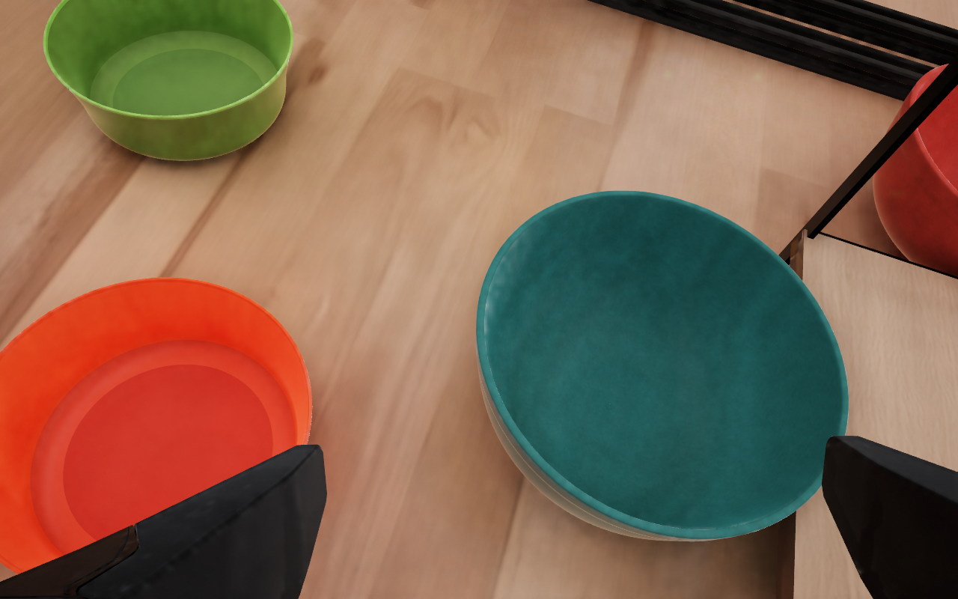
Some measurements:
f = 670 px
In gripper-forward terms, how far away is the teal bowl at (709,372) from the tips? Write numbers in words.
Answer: two hundred nine millimetres
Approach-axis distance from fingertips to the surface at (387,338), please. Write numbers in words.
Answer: two hundred six millimetres
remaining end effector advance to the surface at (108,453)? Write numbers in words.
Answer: one hundred forty-one millimetres
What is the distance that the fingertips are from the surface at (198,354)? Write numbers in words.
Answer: two hundred thirty-seven millimetres
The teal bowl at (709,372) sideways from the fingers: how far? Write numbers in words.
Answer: right: eighty-three millimetres
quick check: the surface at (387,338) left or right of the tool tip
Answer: left
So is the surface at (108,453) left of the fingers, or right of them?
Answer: left
